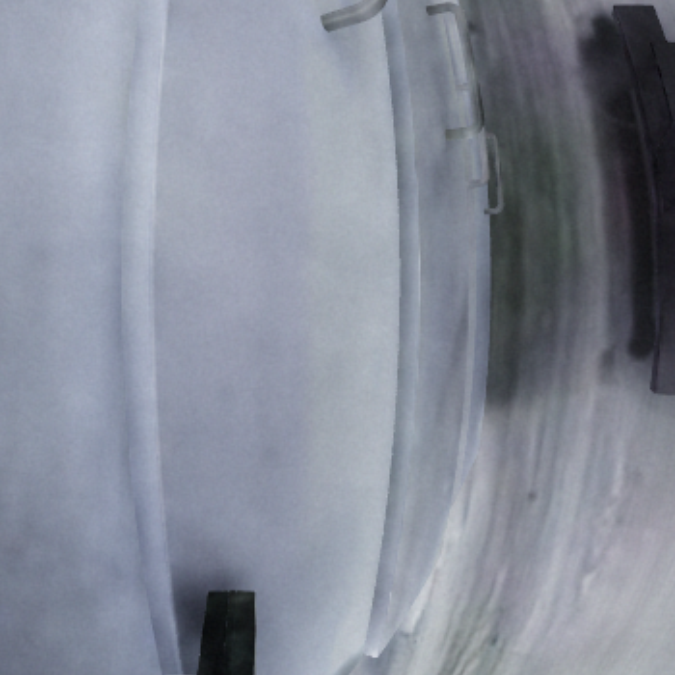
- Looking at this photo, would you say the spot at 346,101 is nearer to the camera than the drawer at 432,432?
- Yes.
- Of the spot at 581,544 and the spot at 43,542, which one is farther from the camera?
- The spot at 581,544 is further away.
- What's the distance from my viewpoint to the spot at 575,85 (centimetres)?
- Estimated at 55.4 cm.
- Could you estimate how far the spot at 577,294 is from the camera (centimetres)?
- Roughly 60.7 cm.
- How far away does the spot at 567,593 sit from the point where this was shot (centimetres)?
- Roughly 62.7 cm from the viewpoint.
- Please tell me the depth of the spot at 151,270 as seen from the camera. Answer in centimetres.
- Roughly 7.5 cm.
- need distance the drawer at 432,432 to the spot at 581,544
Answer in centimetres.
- Roughly 62.1 cm in a straight line.
